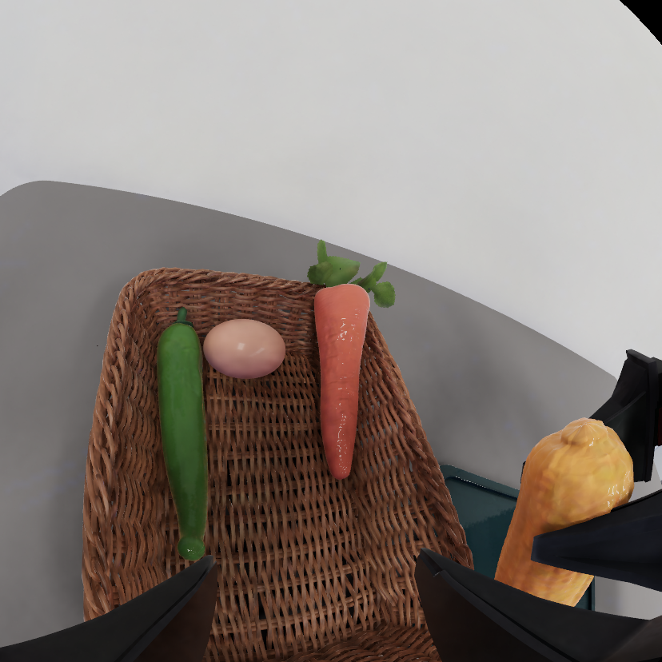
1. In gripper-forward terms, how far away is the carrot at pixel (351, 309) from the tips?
15.8 cm
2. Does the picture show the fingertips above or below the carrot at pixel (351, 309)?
Below
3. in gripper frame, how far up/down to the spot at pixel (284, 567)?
6.8 cm down
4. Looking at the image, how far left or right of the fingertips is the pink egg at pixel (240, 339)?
4.3 cm to the left
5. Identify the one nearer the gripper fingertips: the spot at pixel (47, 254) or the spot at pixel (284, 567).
The spot at pixel (284, 567)
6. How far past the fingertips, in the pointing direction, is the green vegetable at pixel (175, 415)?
11.4 cm
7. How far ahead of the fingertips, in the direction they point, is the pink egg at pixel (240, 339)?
14.9 cm
